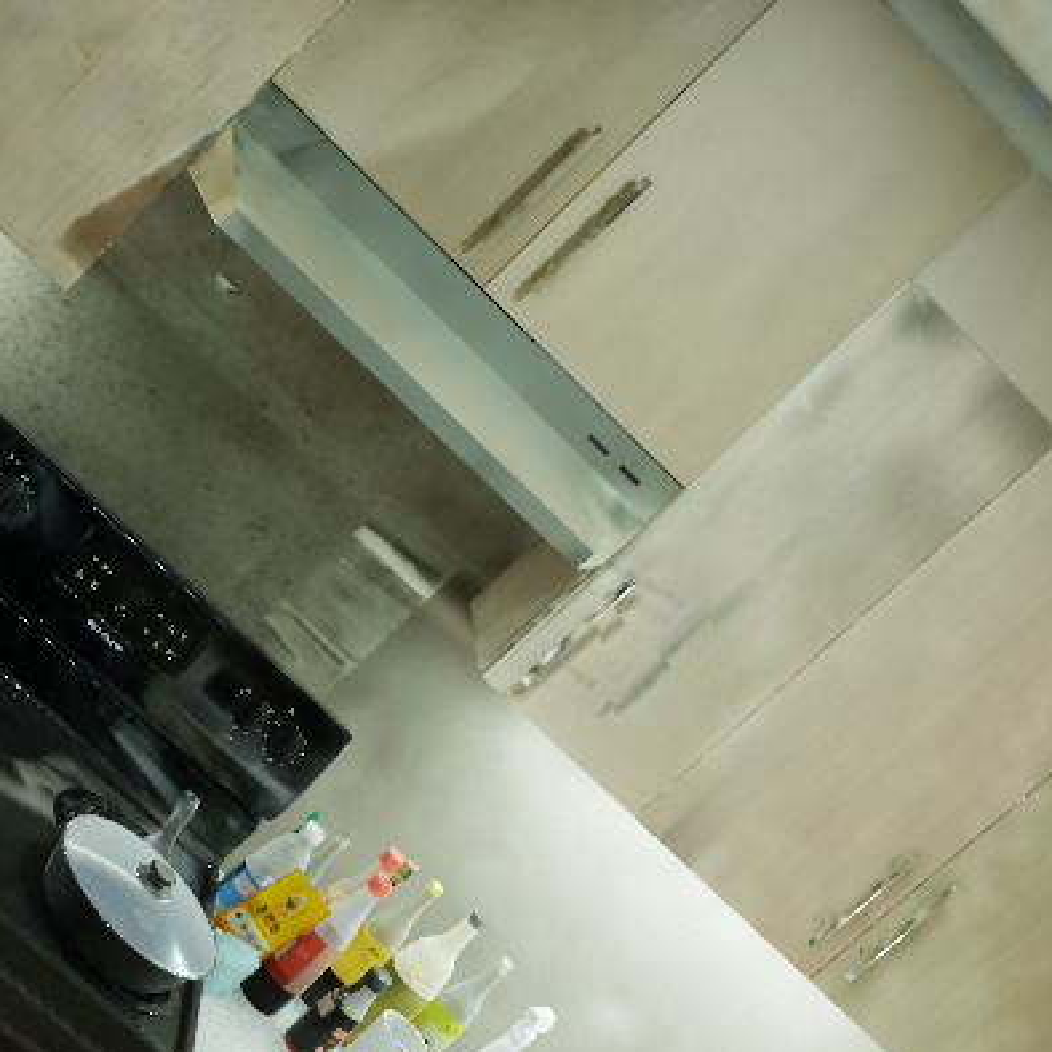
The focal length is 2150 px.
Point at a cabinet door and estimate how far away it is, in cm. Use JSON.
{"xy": [732, 289], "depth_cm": 276.7}
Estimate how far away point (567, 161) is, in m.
2.676
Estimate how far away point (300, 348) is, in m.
3.093
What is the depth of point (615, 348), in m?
2.790
